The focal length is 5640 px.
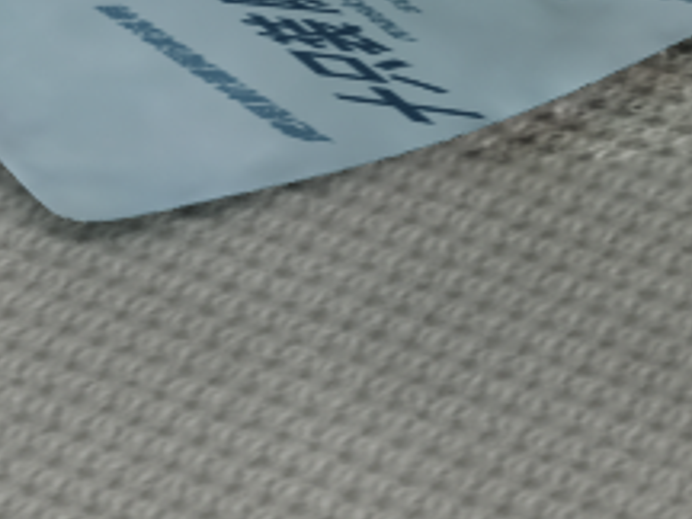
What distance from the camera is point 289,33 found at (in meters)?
1.358

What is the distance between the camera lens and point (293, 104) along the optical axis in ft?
4.390

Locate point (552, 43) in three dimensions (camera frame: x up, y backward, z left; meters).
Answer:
(0.052, -1.363, -0.050)

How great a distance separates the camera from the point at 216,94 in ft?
4.392

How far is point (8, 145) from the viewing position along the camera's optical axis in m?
1.325

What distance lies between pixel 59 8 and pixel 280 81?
59mm

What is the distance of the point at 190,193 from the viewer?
1309 mm

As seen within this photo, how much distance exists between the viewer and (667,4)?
1.376 m

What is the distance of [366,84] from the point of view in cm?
134.6

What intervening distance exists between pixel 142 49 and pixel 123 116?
0.025 meters

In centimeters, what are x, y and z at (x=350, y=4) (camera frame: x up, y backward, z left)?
(6.2, -136.7, -0.1)

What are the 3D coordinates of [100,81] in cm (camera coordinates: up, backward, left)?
(4.2, -134.1, 5.8)

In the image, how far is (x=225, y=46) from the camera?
53.24 inches

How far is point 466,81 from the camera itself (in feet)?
4.430

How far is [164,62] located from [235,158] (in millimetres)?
39

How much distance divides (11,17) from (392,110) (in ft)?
0.318
